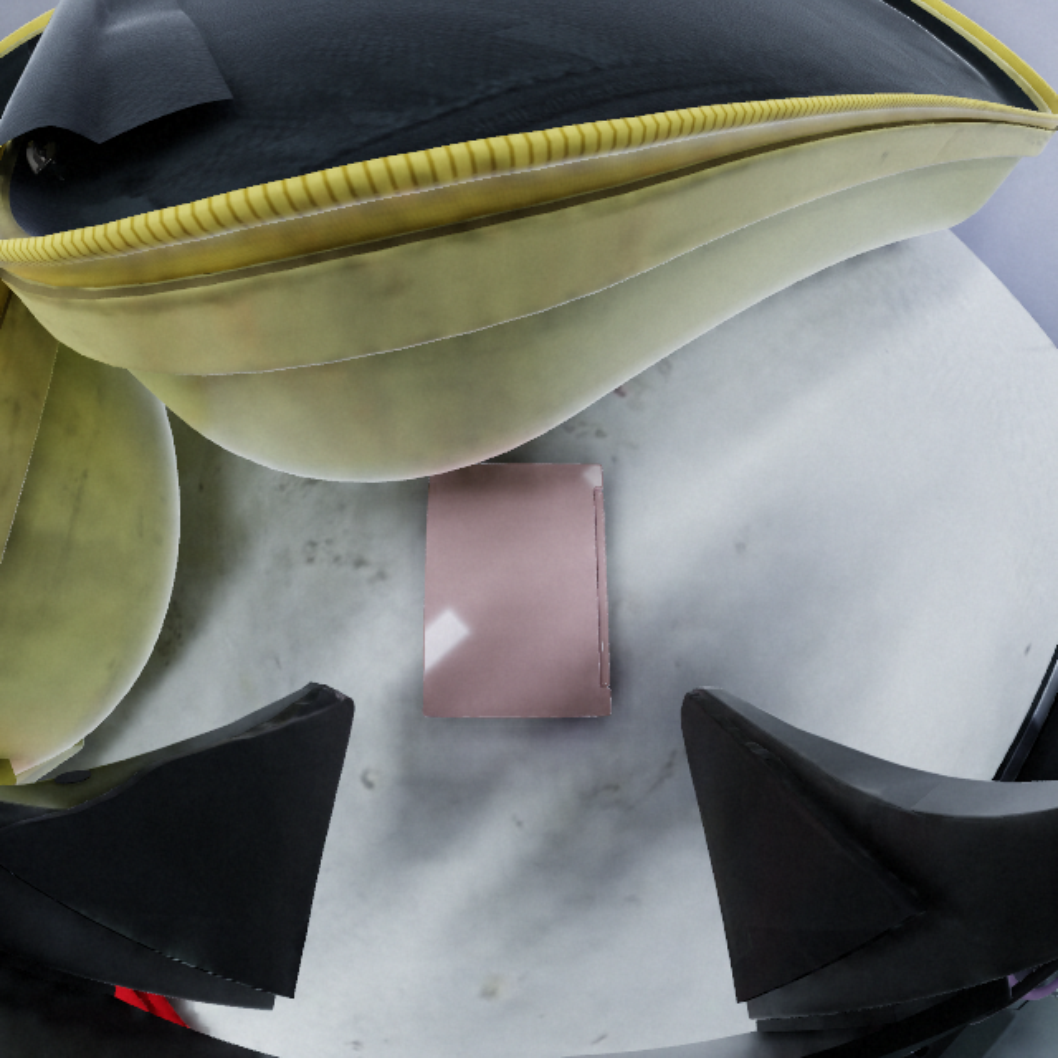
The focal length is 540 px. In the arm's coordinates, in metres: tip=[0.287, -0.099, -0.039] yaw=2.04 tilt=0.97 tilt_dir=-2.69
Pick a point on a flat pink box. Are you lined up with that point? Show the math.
Flat pink box: pixel (544, 582)
Spot straight below the gripper: (514, 684)
Gap right in the image ≈ 0.009 m
Gap up in the image ≈ 0.028 m
Image right, in the arm's axes = (cos(yaw), sin(yaw)) = (cos(2.04), sin(2.04)) = (-0.452, 0.892)
Image up, in the arm's axes = (-sin(yaw), cos(yaw)) = (-0.892, -0.452)
Move = gap right * image right + gap up * image up = 0.009 * (-0.452, 0.892) + 0.028 * (-0.892, -0.452) = (-0.029, -0.005) m
Target = tip + move = (0.287, -0.099) + (-0.029, -0.005) = (0.258, -0.104) m
Length of the move = sqrt((-0.029)^2 + (-0.005)^2) = 0.029 m
Lined up (within 0.02 m)? 0.029 >= 0.02, so no
